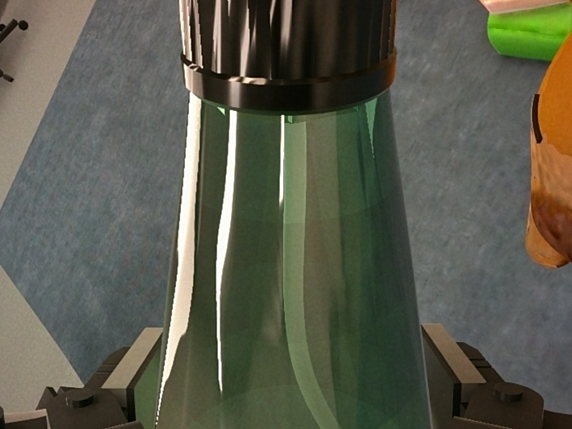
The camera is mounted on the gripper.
Operator: Camera distance of pixel (39, 141)?
A: 191.7 cm
B: 100.8 cm
Robot: B: 100.8 cm
Operator: What depth does the camera see pixel (89, 420) at?
A: 17.9 cm
B: 9.9 cm
C: 5.5 cm
Robot: B: 9.9 cm
Operator: For this image, determine the depth of pixel (442, 118).
A: 48.1 cm
B: 32.0 cm
C: 72.3 cm
Robot: A: 48.1 cm
Operator: What depth does the camera see pixel (471, 307) at?
A: 114.3 cm
B: 69.0 cm
C: 41.6 cm
D: 189.4 cm
Robot: C: 41.6 cm
Operator: please estimate depth for pixel (194, 10)
A: 12.6 cm
B: 7.6 cm
C: 4.5 cm
Robot: B: 7.6 cm
Operator: what is distance of pixel (536, 414) to the camera
A: 10.0 cm
B: 19.9 cm
Robot: A: 10.0 cm
Operator: How far from the camera would you say pixel (85, 56) is?
A: 98.9 cm
B: 62.1 cm
Robot: A: 98.9 cm
Operator: how far is it pixel (442, 118) to pixel (471, 307)
A: 3.8 cm
B: 15.9 cm
C: 7.8 cm
D: 32.7 cm
Robot: B: 15.9 cm
